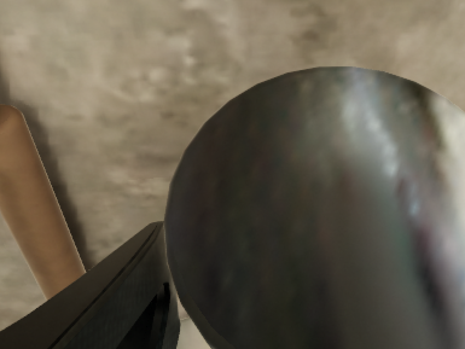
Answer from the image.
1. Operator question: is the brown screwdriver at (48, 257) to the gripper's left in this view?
Yes.
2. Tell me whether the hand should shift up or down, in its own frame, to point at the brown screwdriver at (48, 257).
Down.
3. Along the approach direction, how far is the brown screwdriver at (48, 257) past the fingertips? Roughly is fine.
3 in.
